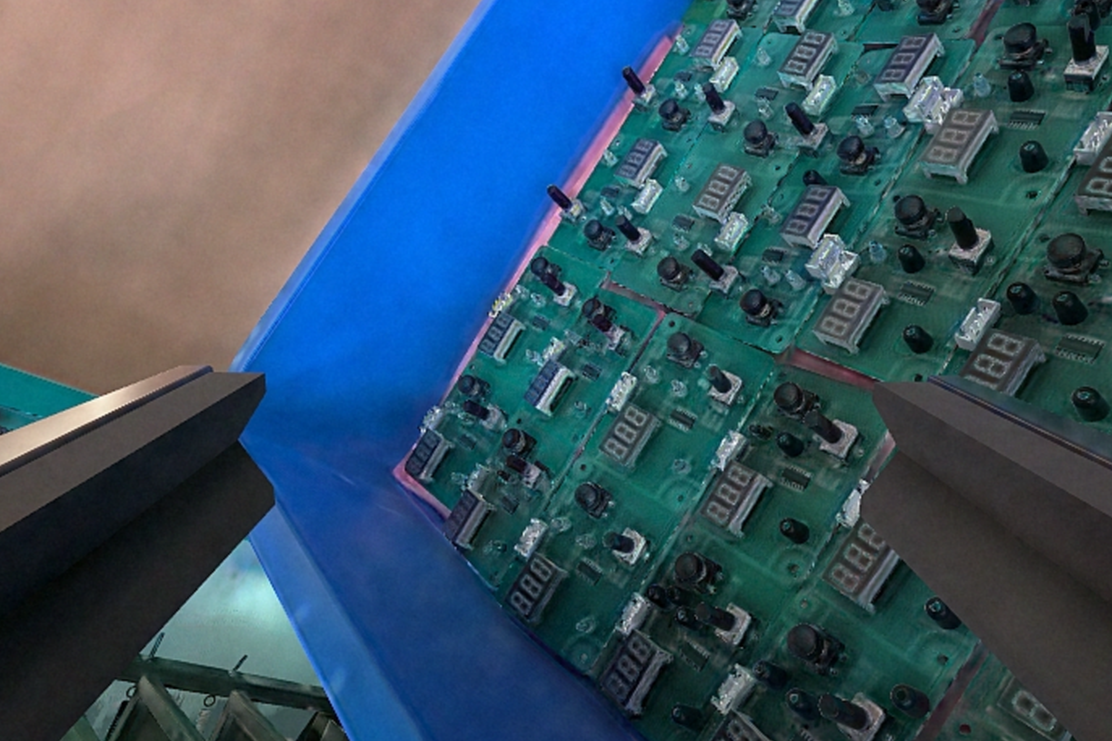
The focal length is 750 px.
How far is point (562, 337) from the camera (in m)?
0.362
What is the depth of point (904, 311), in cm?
25.1
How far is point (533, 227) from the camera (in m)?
0.396
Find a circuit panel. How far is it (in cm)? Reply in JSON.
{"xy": [750, 135], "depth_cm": 32.0}
